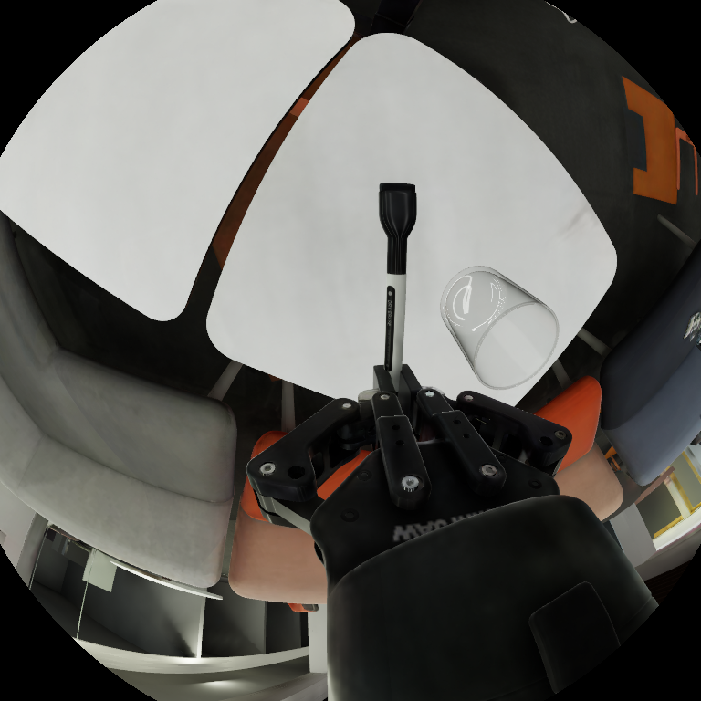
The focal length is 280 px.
[request] What's farther from the viewpoint: the glass cup seen at <507, 319> or point <273, 446>? Use a full sentence.
[reply] Between the glass cup seen at <507, 319> and point <273, 446>, the one lying at greater depth is the glass cup seen at <507, 319>.
[request] Order point <406, 525> and point <160, 309> by distance to the camera: which is closest? Use a full sentence.
[reply] Comparing how far point <406, 525> and point <160, 309> are from the camera, the nearer is point <406, 525>.
[request] the depth at point <248, 252> (centimetres)? Use a full sentence.
[reply] Point <248, 252> lies at roughly 21.8 centimetres from the camera.
[request] Depth-wise, which is further back, point <210, 359> or point <375, 509>? Use a full sentence.
[reply] Out of point <210, 359> and point <375, 509>, the one further from the camera is point <210, 359>.
[request] Can you tell how far point <314, 68> is from the camera (centimetres)? Use a full sentence.
[reply] Along the camera's viewing axis, point <314, 68> is 13.1 centimetres out.
